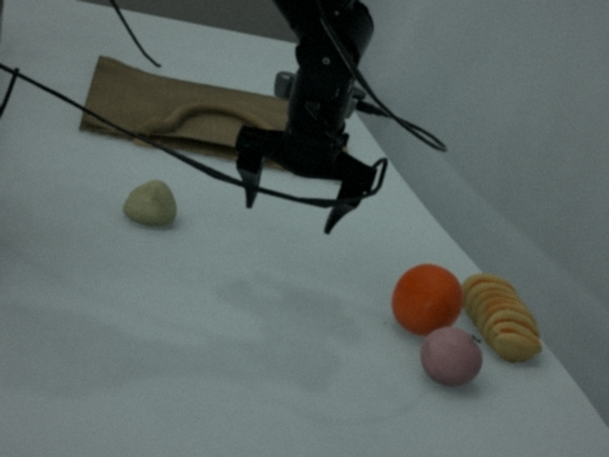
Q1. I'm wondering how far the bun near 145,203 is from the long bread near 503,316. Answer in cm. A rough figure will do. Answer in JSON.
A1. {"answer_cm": 42}

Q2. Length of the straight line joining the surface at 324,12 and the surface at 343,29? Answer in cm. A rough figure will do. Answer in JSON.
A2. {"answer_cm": 2}

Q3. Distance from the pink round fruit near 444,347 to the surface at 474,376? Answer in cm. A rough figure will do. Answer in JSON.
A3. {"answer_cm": 4}

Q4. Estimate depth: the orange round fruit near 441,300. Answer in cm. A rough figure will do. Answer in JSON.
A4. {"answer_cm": 110}

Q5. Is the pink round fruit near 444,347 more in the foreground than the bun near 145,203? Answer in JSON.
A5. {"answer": true}

